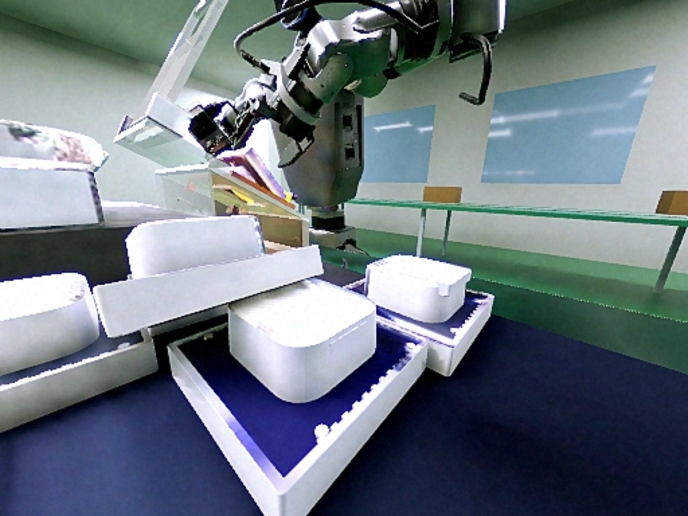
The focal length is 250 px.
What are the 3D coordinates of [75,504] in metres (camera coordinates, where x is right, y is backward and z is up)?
(-0.074, -0.068, -0.068)

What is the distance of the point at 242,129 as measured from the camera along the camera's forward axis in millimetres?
328

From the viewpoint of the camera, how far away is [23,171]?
17.4 centimetres

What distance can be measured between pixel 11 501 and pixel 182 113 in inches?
11.28

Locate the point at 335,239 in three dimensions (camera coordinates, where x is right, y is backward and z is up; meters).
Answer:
(-0.021, -0.588, 0.043)

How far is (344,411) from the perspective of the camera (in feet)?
0.269

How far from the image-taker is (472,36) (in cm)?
28.7

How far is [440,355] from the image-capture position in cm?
12.0

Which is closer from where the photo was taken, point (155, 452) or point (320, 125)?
point (155, 452)

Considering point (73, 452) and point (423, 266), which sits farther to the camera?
point (423, 266)

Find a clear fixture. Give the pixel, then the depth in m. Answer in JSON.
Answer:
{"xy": [157, 128], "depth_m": 0.236}

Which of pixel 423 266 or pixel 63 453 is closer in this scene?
pixel 63 453

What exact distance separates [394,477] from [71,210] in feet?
0.918

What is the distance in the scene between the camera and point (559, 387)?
0.116 m

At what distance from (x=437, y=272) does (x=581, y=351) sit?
9.3 cm

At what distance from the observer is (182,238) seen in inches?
4.08

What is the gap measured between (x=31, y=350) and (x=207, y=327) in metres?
0.070

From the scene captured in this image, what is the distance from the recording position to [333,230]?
606 millimetres
